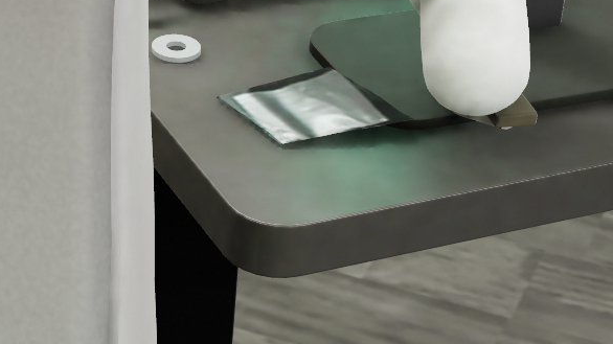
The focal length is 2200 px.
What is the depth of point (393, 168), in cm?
78.6
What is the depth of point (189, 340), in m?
1.142
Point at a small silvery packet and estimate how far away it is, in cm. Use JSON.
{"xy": [328, 94], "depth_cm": 81.8}
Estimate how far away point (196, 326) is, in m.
1.139
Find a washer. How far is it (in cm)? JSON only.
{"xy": [189, 44], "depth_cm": 85.3}
